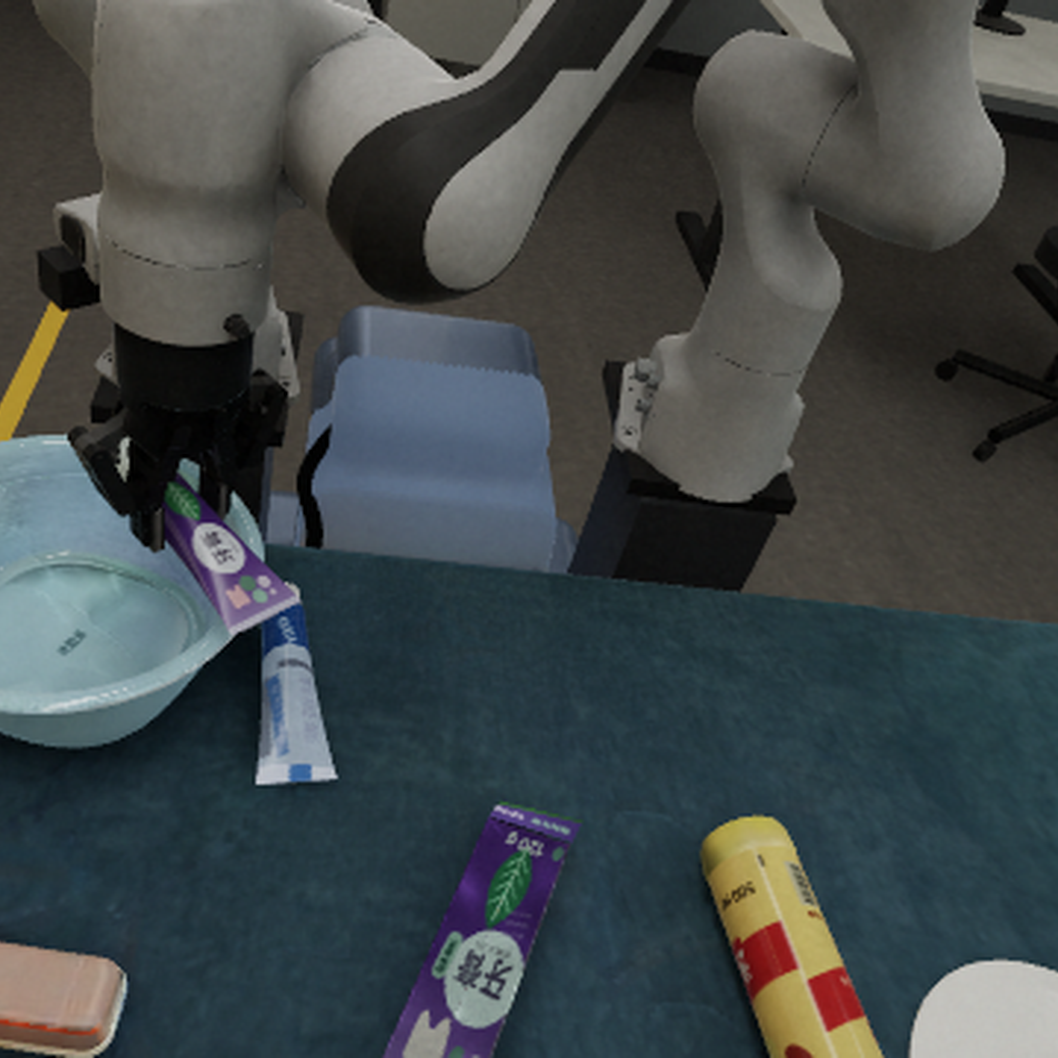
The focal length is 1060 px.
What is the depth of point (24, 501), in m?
0.791
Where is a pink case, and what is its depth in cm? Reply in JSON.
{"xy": [86, 1000], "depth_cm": 56.7}
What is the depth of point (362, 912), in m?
0.662
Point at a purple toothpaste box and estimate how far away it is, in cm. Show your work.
Pixel: (492, 921)
Endpoints: (441, 922), (528, 957)
Apparent size = √((528 − 441)² + (957 − 922)²) = 94 px
Actual size ≈ 5.5 cm
Depth = focal length × actual size / apparent size = 1060 × 5.5 / 94 = 62.0 cm
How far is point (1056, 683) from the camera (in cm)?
94.8
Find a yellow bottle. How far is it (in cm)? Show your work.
Pixel: (806, 1012)
Endpoints: (737, 967), (828, 929)
Apparent size = √((828 − 737)² + (967 − 929)²) = 99 px
Actual size ≈ 6.0 cm
Depth = focal length × actual size / apparent size = 1060 × 6.0 / 99 = 64.2 cm
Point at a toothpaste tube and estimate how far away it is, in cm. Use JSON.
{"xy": [201, 542], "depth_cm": 65.9}
